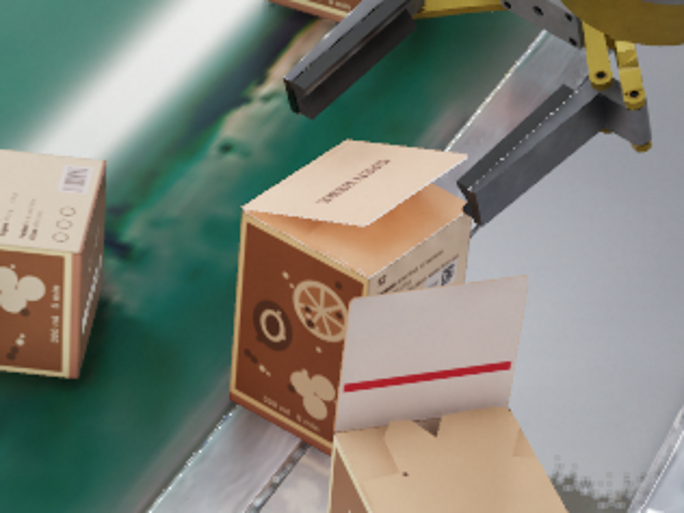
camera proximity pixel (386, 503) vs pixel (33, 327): pixel (386, 503)
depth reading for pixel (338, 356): 145 centimeters
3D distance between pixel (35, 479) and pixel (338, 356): 14 centimeters
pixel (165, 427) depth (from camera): 150 centimeters
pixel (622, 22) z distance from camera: 104 centimeters
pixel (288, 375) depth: 148 centimeters
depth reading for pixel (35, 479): 146 centimeters
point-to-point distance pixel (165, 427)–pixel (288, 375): 6 centimeters
